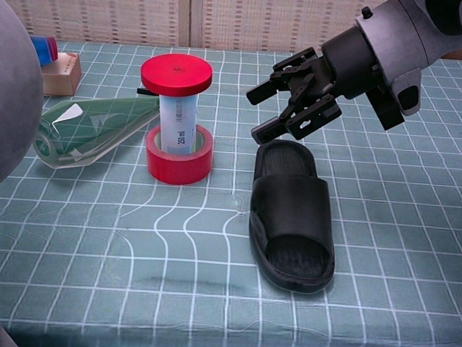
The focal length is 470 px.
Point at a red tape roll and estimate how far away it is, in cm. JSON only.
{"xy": [186, 173], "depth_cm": 68.2}
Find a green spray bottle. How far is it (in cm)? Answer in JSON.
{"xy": [90, 123], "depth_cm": 65.7}
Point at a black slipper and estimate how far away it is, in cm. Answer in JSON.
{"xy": [288, 258], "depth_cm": 58.1}
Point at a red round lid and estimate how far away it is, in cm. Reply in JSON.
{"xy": [161, 74], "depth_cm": 61.7}
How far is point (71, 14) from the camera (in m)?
1.032
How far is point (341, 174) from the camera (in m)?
0.739
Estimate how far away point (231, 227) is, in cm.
63.5
